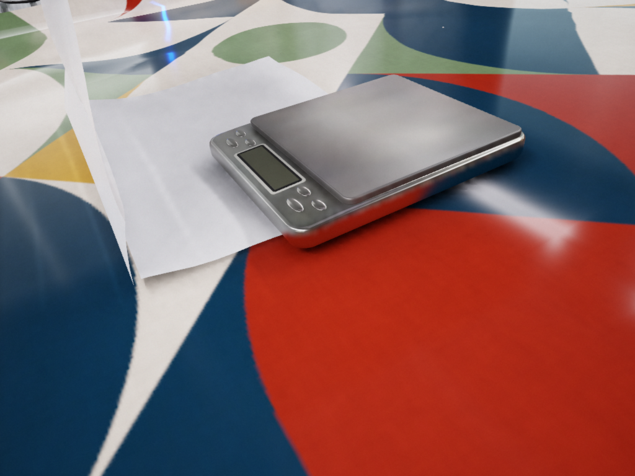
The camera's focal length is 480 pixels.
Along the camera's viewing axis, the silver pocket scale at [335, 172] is 8.1 inches out.
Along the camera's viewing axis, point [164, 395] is 5.8 inches out.
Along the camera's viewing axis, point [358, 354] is 6.0 inches out.
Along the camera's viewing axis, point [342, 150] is 8.7 inches out.
